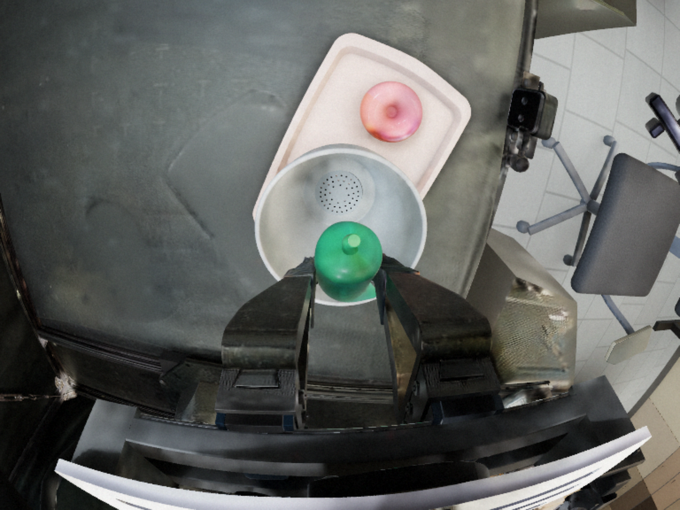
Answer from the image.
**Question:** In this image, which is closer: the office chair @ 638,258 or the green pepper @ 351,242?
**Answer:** The green pepper.

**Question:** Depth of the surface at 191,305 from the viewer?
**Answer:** Approximately 395 mm.

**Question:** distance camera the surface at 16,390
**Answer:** Approximately 346 mm.

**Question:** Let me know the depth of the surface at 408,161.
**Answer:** Approximately 310 mm.

